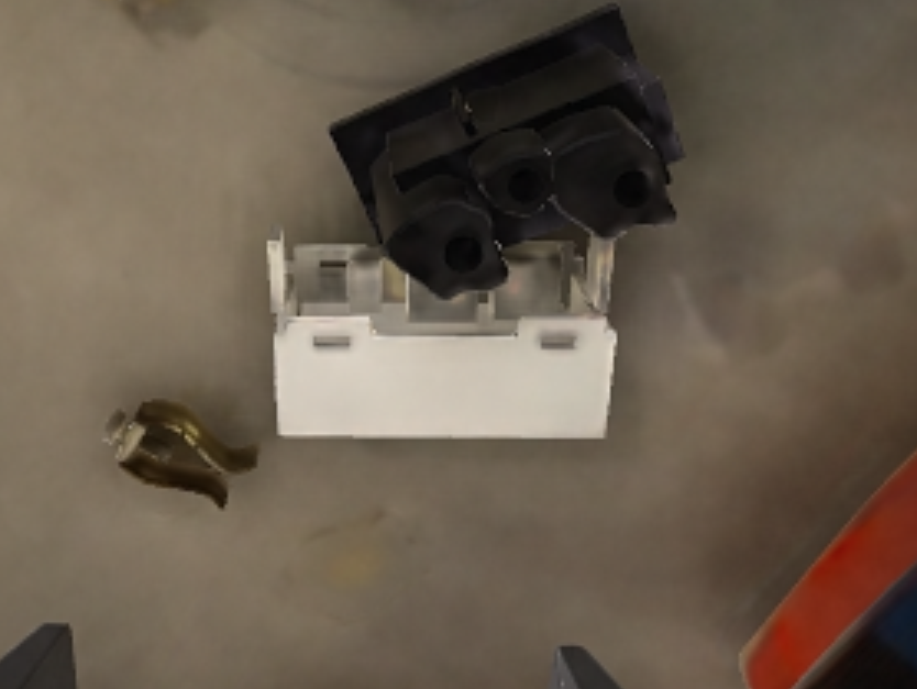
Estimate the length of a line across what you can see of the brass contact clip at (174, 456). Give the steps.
Actual size ≈ 1.2 cm
Endpoints: (160, 487), (195, 416)
Size in the image = √((195 − 160)² + (487 − 416)²) = 79 px
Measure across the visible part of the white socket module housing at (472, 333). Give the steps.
Actual size ≈ 4.2 cm
Endpoints: (273, 329), (616, 336)
Size in the image = √((616 − 273)² + (336 − 329)²) = 343 px
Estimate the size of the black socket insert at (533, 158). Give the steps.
Actual size ≈ 3.7 cm
Endpoints: (373, 227), (667, 102)
Size in the image = √((667 − 373)² + (227 − 102)²) = 319 px
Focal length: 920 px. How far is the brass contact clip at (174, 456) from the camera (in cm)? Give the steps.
Distance from the camera = focal length × actual size / size in the image = 920 × 1.2 / 79 = 14.0 cm
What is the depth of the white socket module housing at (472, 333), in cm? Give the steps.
Distance from the camera = focal length × actual size / size in the image = 920 × 4.2 / 343 = 11.3 cm
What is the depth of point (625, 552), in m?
0.150
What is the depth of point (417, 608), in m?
0.156
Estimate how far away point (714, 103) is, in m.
0.122
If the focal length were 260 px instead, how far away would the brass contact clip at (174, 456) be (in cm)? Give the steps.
Distance from the camera = focal length × actual size / size in the image = 260 × 1.2 / 79 = 3.9 cm
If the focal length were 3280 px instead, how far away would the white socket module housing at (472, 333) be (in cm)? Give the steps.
Distance from the camera = focal length × actual size / size in the image = 3280 × 4.2 / 343 = 40.2 cm
